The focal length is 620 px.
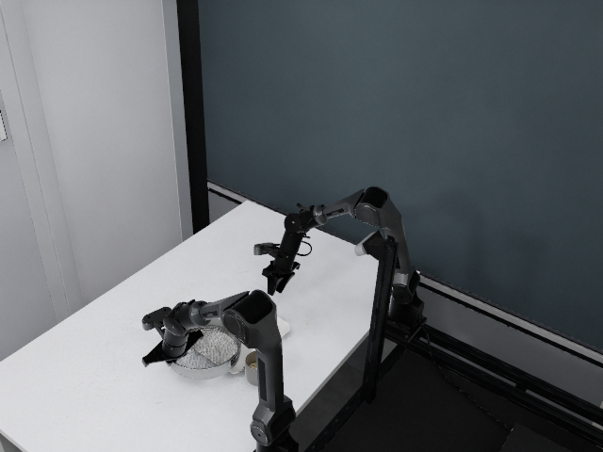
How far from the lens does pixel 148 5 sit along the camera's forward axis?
7.488 ft

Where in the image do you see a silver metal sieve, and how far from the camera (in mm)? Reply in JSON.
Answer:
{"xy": [217, 373], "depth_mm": 1612}

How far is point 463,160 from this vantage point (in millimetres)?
1987

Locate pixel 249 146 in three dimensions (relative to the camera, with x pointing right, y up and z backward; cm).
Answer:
(-21.3, 32.5, -254.8)

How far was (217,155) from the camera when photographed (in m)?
2.693

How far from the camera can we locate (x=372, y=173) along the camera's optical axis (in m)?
2.228

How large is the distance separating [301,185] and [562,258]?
100.4 centimetres

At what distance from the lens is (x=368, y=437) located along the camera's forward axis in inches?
62.06

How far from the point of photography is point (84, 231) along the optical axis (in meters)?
2.409

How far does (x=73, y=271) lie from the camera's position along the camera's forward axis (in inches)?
95.51

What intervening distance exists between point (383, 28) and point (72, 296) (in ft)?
5.103

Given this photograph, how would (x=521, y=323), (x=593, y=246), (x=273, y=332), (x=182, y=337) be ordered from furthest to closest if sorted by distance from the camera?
1. (x=521, y=323)
2. (x=593, y=246)
3. (x=182, y=337)
4. (x=273, y=332)

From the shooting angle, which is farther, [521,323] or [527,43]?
[521,323]

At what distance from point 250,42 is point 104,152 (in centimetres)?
68.3

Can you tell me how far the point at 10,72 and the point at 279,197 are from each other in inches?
42.95

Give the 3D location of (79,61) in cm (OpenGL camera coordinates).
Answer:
(-75.4, 55.8, -212.2)

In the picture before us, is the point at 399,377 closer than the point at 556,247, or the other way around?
the point at 399,377

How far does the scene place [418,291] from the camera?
2.340 m
